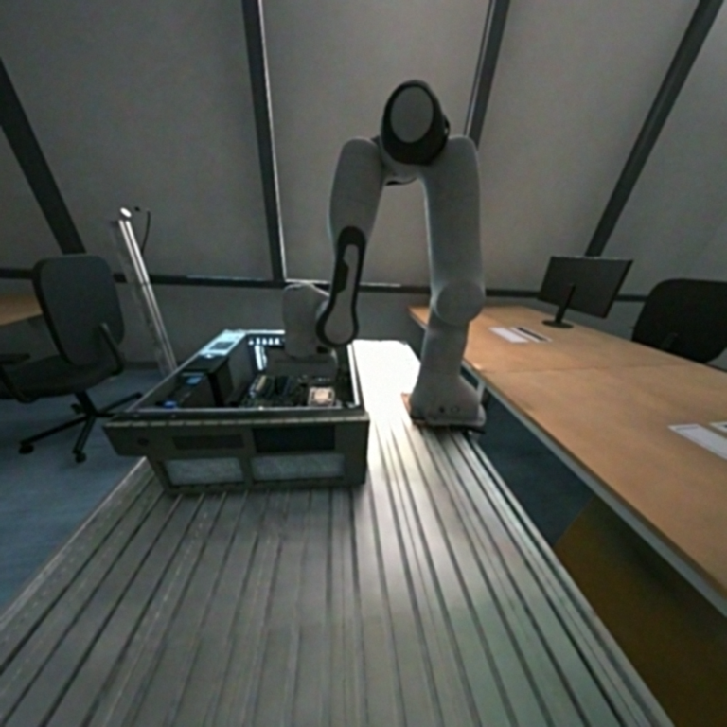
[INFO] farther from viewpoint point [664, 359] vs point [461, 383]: Point [664, 359].
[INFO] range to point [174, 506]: 43.7 centimeters.
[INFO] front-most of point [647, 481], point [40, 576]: Point [40, 576].
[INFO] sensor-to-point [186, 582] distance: 34.6 centimeters.
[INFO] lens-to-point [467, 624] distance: 31.8 centimeters.
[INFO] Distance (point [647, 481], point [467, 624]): 66.2 centimeters.
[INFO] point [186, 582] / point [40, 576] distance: 20.4 centimeters.
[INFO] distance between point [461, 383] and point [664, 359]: 150.6 centimeters.
